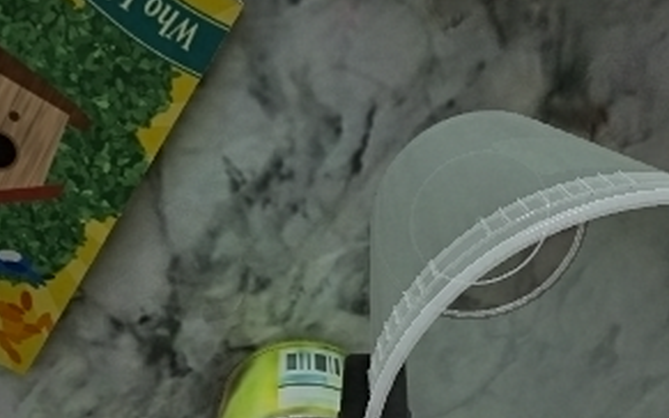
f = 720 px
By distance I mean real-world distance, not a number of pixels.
Query: Kindly provide the distance between the point at (635, 122) and the point at (201, 407).
Result: around 24.7 centimetres
Query: How far does the camera sit from the point at (373, 113)?
Result: around 30.8 centimetres
Query: What's the depth of the point at (550, 42) in this frame?
Result: around 30.1 centimetres
Query: Next, the distance between the point at (373, 113) and the point at (550, 42).
Result: around 7.9 centimetres
Query: In this picture, how far from the camera is the point at (345, 292)?
Result: around 33.8 centimetres
